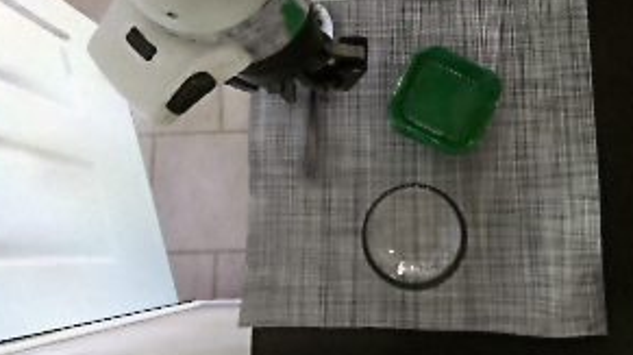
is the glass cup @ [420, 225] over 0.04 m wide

yes

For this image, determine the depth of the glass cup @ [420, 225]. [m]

0.45 m

